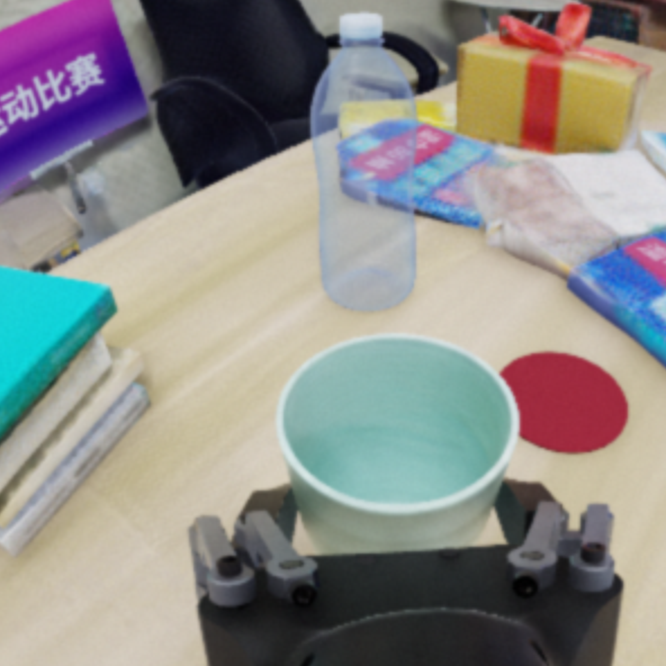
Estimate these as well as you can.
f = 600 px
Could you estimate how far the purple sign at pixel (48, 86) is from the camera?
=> I'd estimate 139.7 cm.
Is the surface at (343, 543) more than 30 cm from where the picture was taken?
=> no
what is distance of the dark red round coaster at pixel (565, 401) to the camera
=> That's 36.4 cm.
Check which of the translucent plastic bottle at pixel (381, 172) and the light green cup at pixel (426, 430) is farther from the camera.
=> The translucent plastic bottle is more distant.
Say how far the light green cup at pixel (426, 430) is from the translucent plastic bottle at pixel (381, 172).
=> Roughly 19.7 cm in a straight line.
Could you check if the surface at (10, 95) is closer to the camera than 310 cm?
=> yes
